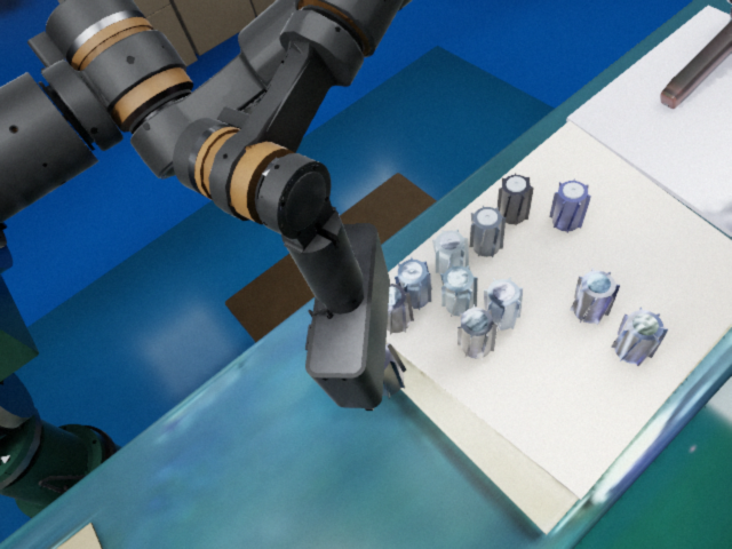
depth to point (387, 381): 0.58m.
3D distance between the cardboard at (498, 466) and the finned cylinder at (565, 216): 0.36m.
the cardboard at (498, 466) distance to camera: 0.64m.
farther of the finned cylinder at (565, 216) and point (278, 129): The finned cylinder at (565, 216).
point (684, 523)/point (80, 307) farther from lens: Point (80, 307).
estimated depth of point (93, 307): 1.85m.
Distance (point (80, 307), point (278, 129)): 1.79m.
